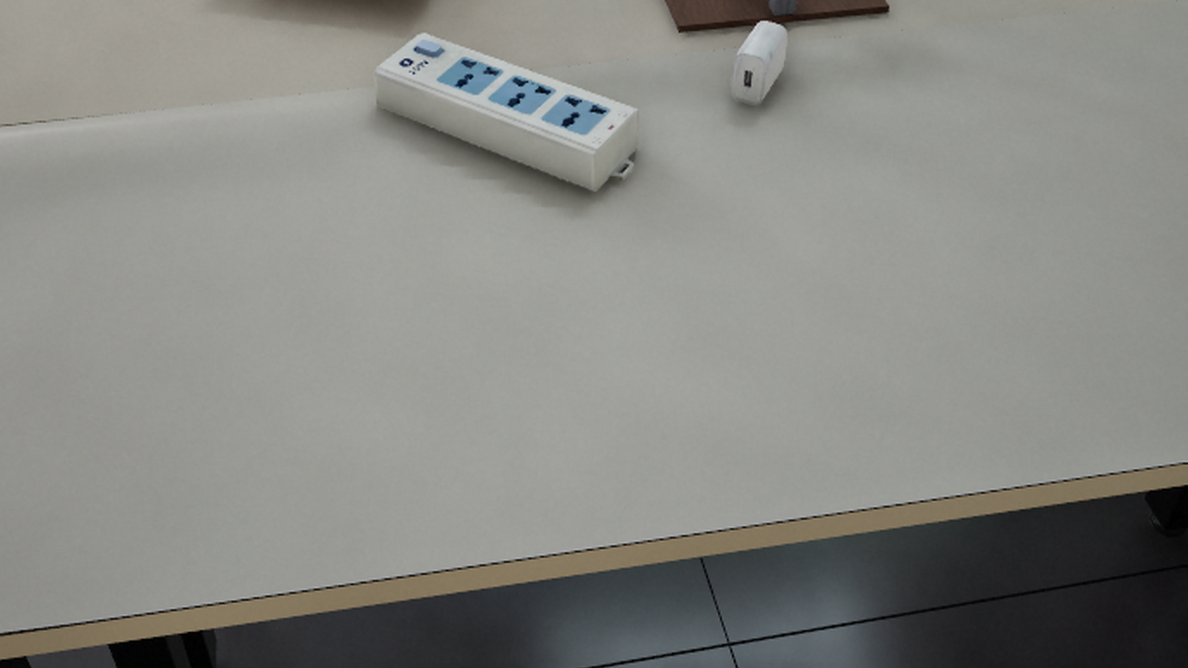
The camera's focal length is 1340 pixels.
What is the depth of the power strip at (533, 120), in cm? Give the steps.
True span ≈ 18.0 cm
Edges: (378, 65), (629, 155)
Span in pixels = sqrt((629 - 378)^2 + (155 - 65)^2) = 267 px
Depth = focal length * true span / span in pixels = 1340 * 18.0 / 267 = 90.3 cm
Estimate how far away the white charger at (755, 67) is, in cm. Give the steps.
True span ≈ 5.9 cm
Edges: (735, 98), (782, 26)
Span in pixels = sqrt((782 - 735)^2 + (98 - 26)^2) = 86 px
Depth = focal length * true span / span in pixels = 1340 * 5.9 / 86 = 91.9 cm
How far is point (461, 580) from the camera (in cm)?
64.2
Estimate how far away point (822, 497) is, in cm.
66.1
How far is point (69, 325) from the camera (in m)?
0.763
